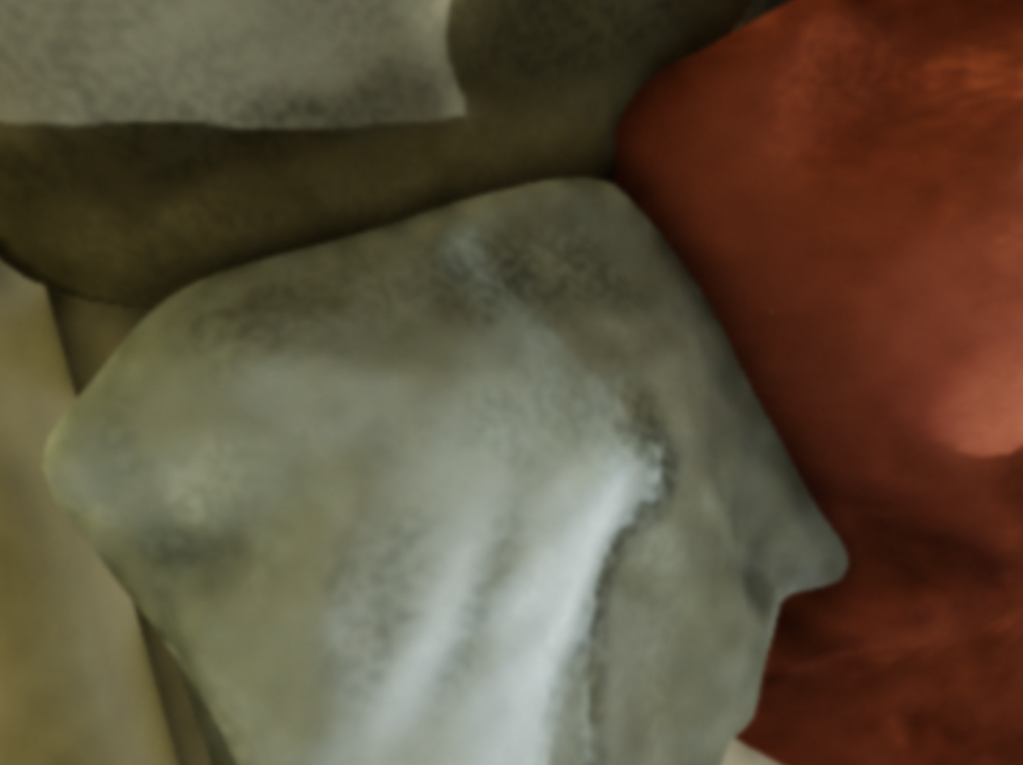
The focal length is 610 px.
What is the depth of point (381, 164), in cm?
18.8
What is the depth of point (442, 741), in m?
0.12
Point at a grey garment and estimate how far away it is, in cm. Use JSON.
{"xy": [425, 497], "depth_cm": 12.8}
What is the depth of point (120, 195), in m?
0.16
